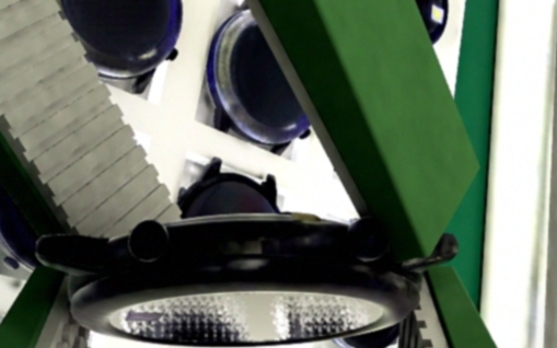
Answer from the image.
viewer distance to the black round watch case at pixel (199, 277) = 9.2 cm.
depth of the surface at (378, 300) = 10.3 cm.
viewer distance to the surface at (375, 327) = 12.1 cm.
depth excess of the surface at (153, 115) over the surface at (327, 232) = 16.1 cm.
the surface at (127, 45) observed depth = 24.8 cm.
